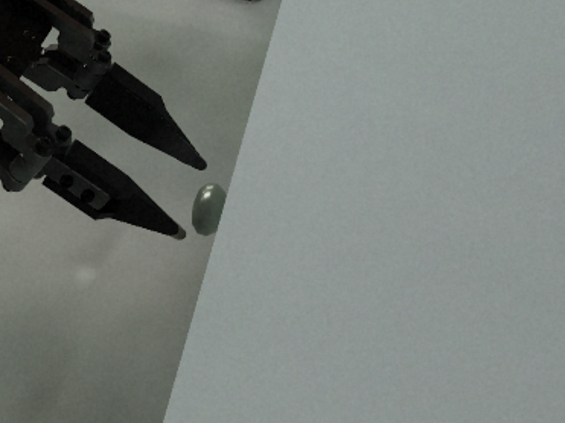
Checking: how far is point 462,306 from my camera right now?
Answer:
18.9 cm
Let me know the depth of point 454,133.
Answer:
23.5 cm
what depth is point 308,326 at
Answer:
17.7 cm
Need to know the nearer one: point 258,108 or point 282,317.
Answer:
point 282,317
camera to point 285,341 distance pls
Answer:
17.4 cm
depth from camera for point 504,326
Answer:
18.7 cm
